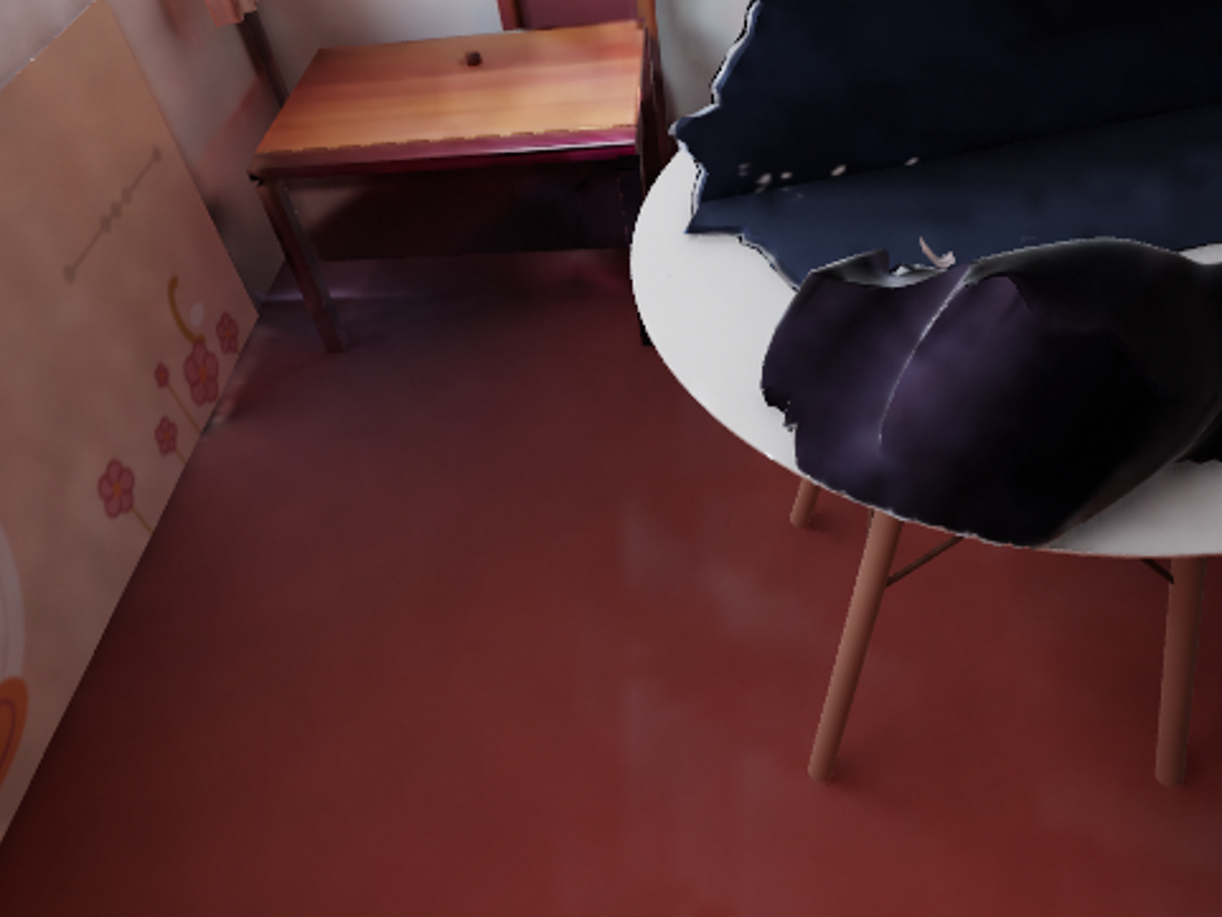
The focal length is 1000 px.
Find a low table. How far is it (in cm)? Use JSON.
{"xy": [331, 179], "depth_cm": 190.4}
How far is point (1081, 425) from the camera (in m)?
0.653
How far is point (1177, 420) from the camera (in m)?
0.676
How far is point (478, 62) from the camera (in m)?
2.039
